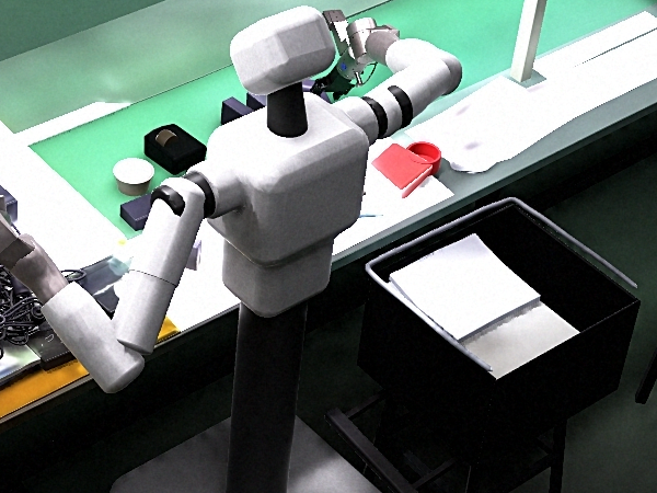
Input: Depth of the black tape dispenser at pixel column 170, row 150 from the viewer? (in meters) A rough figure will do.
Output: About 4.0 meters
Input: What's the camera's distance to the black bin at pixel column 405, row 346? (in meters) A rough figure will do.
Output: About 3.9 meters
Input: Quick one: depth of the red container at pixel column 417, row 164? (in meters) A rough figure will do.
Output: About 4.0 meters
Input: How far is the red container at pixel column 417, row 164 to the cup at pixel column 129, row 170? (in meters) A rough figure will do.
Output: About 0.6 meters
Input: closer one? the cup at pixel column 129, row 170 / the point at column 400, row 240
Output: The cup at pixel column 129, row 170
